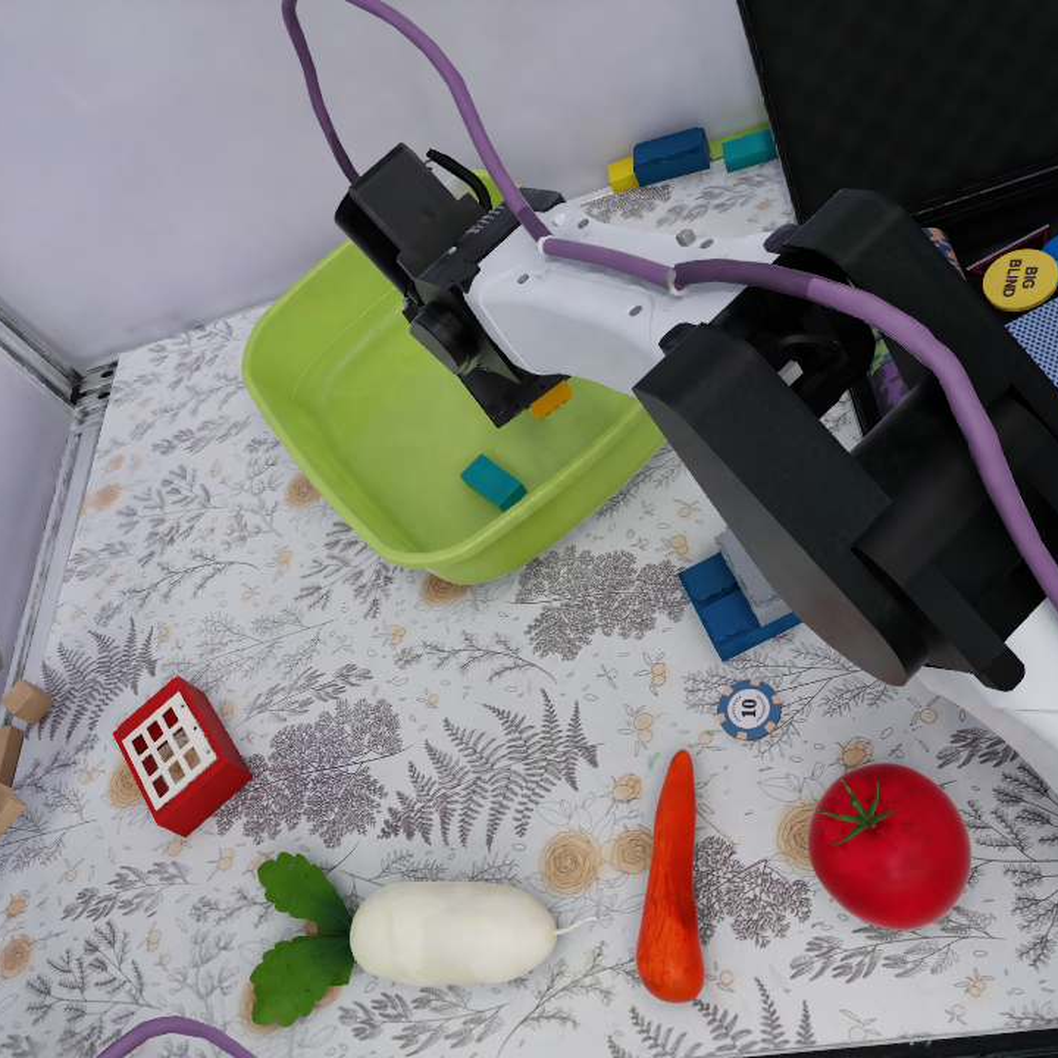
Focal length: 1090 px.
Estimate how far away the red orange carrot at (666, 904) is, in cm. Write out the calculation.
Physical size ≈ 11.8 cm
Endpoints: (660, 792), (672, 1003)
Size in pixels = √((672 − 660)² + (1003 − 792)²) = 211 px
Depth = focal length × physical size / size in pixels = 1090 × 11.8 / 211 = 61.0 cm
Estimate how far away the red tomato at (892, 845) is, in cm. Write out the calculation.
Physical size ≈ 7.9 cm
Endpoints: (836, 902), (946, 792)
Size in pixels = √((946 − 836)² + (902 − 792)²) = 156 px
Depth = focal length × physical size / size in pixels = 1090 × 7.9 / 156 = 55.2 cm
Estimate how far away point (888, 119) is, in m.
0.77
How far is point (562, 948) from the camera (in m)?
0.65
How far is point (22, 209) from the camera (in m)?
1.00
